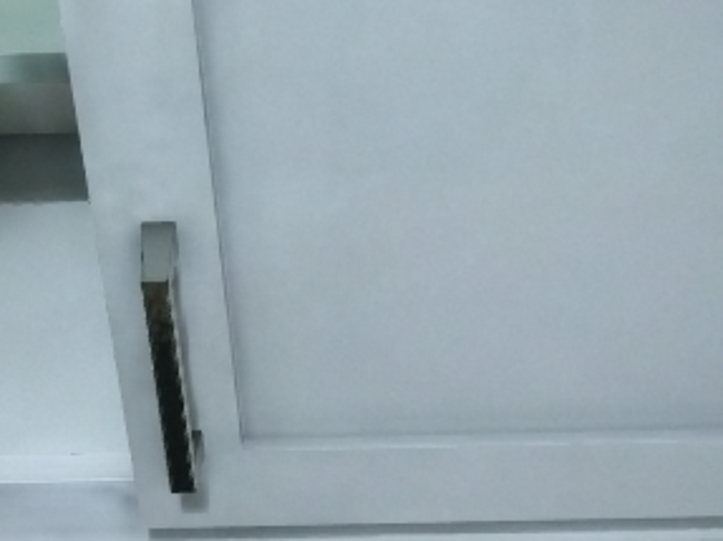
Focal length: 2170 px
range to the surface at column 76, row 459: 44in
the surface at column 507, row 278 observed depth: 40in
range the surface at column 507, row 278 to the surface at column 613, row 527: 8in
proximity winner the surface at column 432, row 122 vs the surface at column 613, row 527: The surface at column 432, row 122
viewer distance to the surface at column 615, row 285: 40in
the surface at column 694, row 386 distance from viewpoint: 41in
